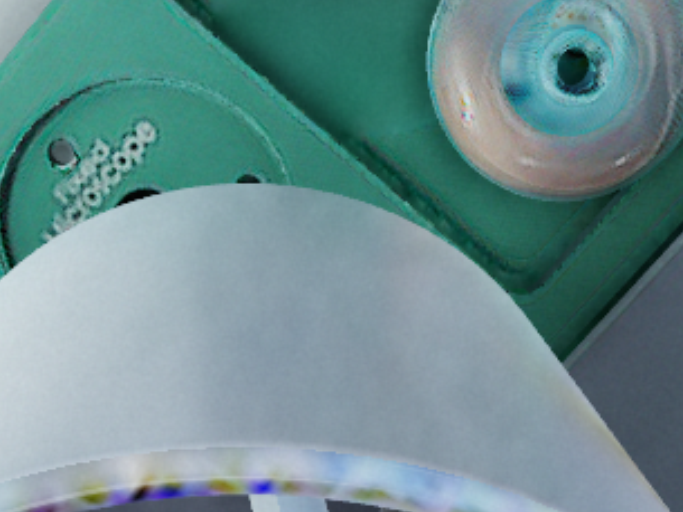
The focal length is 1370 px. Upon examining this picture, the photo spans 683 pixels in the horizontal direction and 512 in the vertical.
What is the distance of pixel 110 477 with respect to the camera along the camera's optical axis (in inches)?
2.85

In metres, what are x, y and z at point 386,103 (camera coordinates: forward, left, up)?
(0.217, -0.007, 0.024)

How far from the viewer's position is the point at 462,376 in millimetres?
95

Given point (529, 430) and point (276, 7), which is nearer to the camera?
point (529, 430)

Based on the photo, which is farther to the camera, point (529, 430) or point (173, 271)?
point (173, 271)

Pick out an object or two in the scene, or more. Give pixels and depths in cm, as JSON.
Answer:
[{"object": "small round spool", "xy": [545, 1], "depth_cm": 20.7}]

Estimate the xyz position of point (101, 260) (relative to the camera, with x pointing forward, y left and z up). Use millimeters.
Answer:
(125, 22, 0)

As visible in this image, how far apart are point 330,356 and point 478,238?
134 mm

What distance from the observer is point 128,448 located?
7.3cm

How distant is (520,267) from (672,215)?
0.025 m

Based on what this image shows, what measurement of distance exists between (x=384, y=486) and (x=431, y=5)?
15.1 centimetres

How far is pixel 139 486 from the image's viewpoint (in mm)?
73

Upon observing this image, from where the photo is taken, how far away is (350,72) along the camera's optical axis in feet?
0.708

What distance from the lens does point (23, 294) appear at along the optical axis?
126 millimetres

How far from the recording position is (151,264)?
11.7cm

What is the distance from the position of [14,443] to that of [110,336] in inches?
0.76

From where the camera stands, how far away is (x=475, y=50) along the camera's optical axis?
0.207 meters
